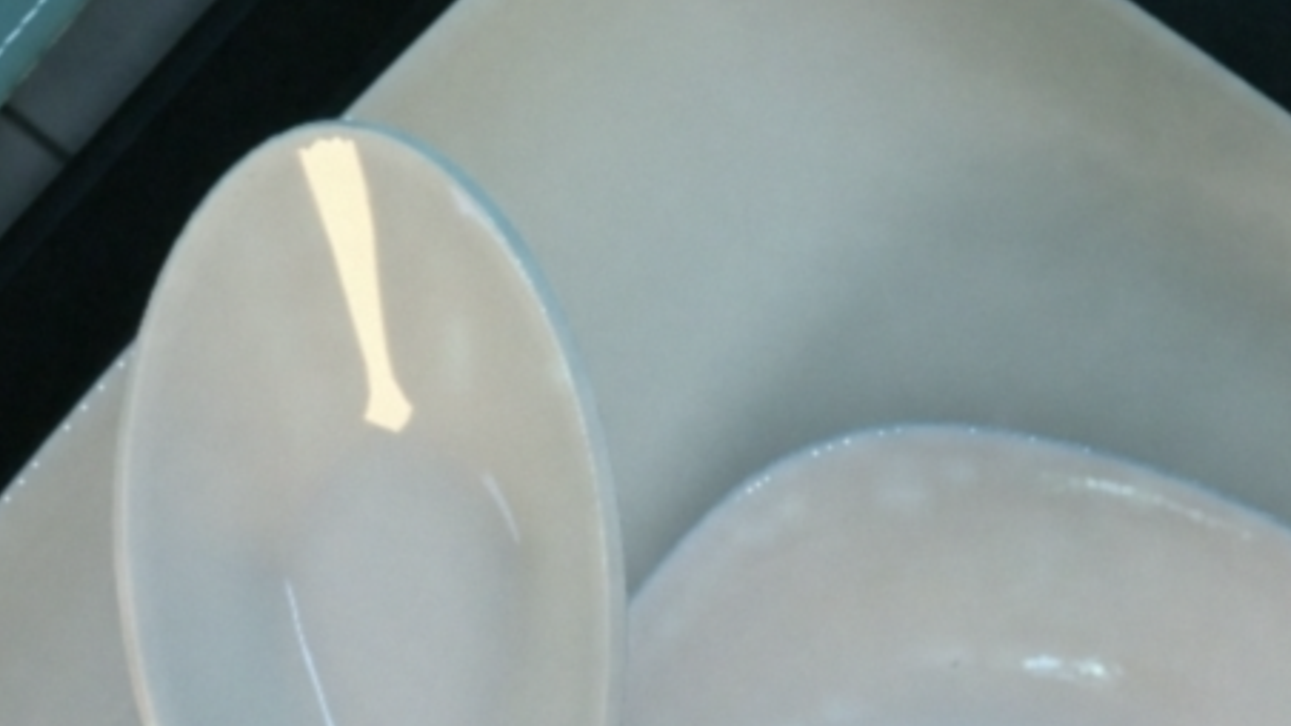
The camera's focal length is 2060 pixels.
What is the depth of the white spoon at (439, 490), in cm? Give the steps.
Real span ~ 3.9 cm
Opposite edges: (114, 490), (616, 490)
Span in the image = 616 - 114 = 502 px
Depth = focal length * real span / span in the image = 2060 * 3.9 / 502 = 16.0 cm
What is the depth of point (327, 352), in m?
0.166
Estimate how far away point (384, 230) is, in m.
0.162
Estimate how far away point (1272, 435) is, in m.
0.275
